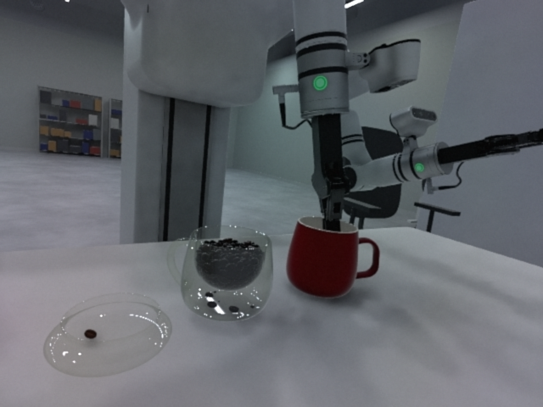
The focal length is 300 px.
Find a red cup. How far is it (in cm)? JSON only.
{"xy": [309, 254], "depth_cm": 35.9}
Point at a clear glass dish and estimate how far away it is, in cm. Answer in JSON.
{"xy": [142, 339], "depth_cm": 22.9}
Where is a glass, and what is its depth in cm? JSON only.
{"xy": [231, 293], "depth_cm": 27.7}
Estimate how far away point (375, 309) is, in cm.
36.1
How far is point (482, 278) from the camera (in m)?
0.51
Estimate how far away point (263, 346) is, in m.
0.27
